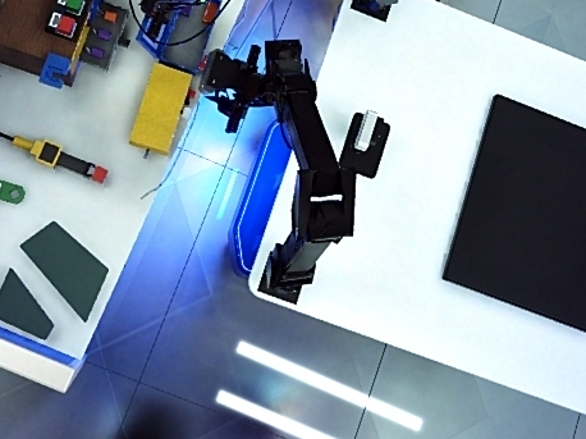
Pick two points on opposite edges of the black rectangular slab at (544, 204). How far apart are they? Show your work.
Physical size ≈ 39.9 cm
Edge pixels: (516, 306), (568, 121)
Apparent size = √((568 − 516)² + (306 − 121)²) = 192 px
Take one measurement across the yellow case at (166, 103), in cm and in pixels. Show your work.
Physical size ≈ 16.3 cm
Edge pixels: (151, 150), (177, 70)
Apparent size = √((177 − 151)² + (150 − 70)²) = 84 px
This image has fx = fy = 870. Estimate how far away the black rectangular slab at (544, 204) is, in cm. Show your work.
Depth = focal length × physical size / apparent size = 870 × 39.9 / 192 = 180.8 cm
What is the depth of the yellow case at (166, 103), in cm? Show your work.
Depth = focal length × physical size / apparent size = 870 × 16.3 / 84 = 168.8 cm
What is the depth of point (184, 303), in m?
2.347
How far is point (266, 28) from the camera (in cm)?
253.8
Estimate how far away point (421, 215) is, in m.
1.716
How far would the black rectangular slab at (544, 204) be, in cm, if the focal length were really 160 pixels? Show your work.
Depth = focal length × physical size / apparent size = 160 × 39.9 / 192 = 33.2 cm
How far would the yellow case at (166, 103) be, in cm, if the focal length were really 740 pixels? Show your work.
Depth = focal length × physical size / apparent size = 740 × 16.3 / 84 = 143.6 cm
